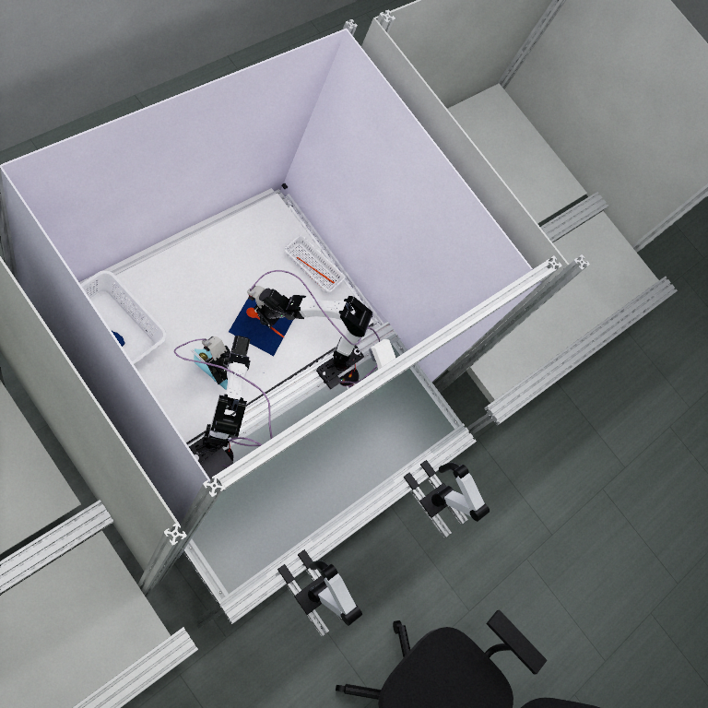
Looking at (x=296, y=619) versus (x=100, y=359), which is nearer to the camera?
(x=100, y=359)

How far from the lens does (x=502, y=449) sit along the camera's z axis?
4.326 meters

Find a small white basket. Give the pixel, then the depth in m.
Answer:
(300, 239), 3.518 m

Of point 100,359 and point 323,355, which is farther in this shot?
point 323,355

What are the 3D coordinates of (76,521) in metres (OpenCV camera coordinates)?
(-0.943, 0.568, 2.888)

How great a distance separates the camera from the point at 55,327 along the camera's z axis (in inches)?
109.66

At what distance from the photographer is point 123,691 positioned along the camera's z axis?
8.989 ft

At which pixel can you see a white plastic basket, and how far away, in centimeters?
[137, 337], 318.5 centimeters

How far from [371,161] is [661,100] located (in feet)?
4.607

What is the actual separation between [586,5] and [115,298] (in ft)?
7.683

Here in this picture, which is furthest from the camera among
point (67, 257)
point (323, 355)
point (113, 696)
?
point (323, 355)

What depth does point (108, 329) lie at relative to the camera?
2.208 metres

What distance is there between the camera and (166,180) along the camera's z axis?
295.3 cm

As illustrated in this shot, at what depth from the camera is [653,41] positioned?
3504mm

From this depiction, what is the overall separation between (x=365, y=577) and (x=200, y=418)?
1239 mm

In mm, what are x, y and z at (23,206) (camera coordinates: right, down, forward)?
(-890, -396, 2294)

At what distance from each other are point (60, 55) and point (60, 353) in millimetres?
2196

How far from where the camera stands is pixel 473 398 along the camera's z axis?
172.63 inches

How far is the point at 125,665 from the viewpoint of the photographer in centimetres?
277.3
